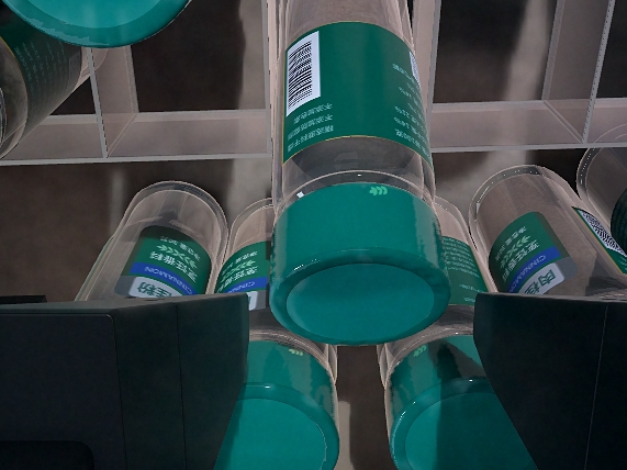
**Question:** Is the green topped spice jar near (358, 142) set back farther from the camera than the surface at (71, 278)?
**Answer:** No.

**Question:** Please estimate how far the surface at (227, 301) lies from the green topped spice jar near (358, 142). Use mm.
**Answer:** 58

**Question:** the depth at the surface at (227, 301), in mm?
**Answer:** 119

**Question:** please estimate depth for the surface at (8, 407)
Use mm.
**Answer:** 74

